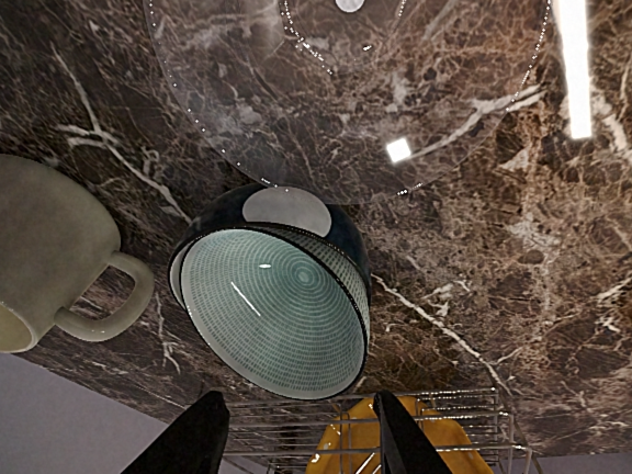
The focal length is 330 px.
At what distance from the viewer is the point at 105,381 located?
18.00 inches

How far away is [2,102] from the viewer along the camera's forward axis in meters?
0.192

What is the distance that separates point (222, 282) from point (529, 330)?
26.9 centimetres

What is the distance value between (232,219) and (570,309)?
0.281 metres

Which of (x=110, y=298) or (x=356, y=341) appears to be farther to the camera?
(x=110, y=298)

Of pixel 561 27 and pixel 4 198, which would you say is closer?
pixel 561 27

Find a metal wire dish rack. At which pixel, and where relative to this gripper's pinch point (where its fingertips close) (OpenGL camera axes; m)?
(531,454), offset (0.189, -0.144, -0.191)

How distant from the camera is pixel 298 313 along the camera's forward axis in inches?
8.84

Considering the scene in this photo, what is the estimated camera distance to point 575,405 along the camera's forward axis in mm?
383

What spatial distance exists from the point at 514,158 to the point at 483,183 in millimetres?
21

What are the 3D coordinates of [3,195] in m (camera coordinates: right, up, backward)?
(-0.172, 0.023, -0.191)

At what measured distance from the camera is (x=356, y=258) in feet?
0.534

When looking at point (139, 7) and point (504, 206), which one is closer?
point (139, 7)

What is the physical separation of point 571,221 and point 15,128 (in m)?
0.345

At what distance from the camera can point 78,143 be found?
205 millimetres

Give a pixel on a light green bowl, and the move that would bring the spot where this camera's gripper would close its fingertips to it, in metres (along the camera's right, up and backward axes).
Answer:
(297, 282), offset (-0.009, 0.014, -0.135)

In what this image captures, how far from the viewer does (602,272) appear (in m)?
0.233

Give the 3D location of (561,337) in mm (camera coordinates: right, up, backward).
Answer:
(224, -92, -292)

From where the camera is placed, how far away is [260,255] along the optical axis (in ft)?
0.700
